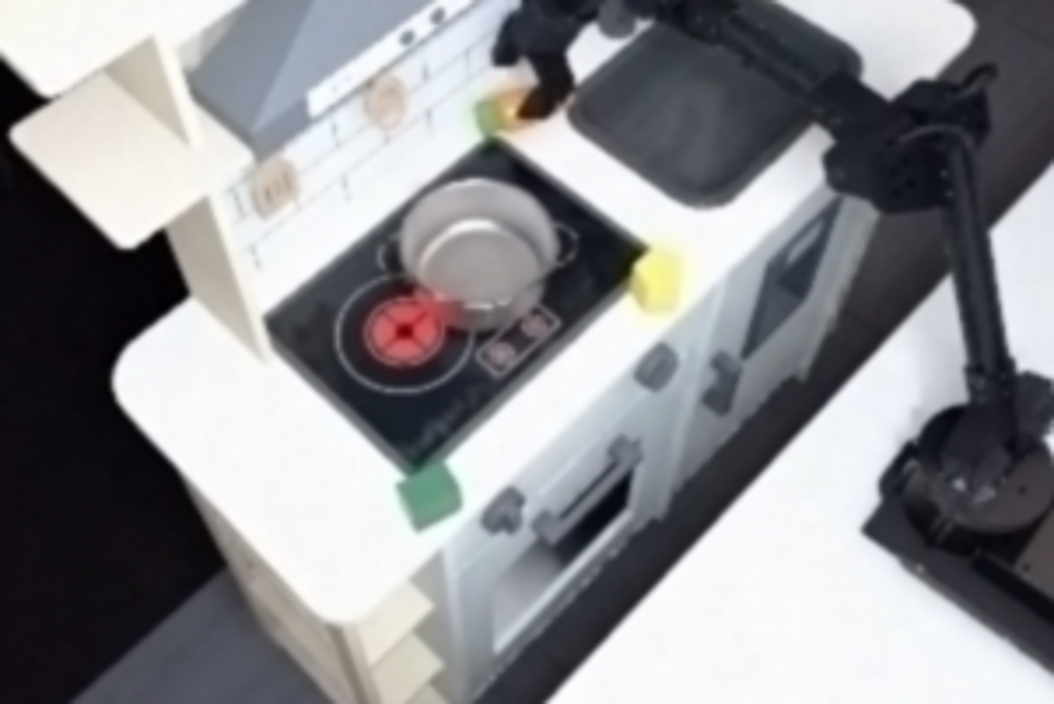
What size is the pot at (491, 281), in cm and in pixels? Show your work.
True span ≈ 12.6 cm
Opposite edges: (424, 310), (531, 192)
Apparent span = √((531 - 424)² + (310 - 192)²) = 159 px
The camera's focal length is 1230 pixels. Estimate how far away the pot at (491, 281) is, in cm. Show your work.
Distance = focal length × true span / apparent span = 1230 × 12.6 / 159 = 97.5 cm
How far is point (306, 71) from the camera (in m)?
0.733
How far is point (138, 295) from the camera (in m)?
1.658
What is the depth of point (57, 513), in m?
1.483
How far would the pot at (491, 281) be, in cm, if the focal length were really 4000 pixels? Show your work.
Distance = focal length × true span / apparent span = 4000 × 12.6 / 159 = 317.0 cm
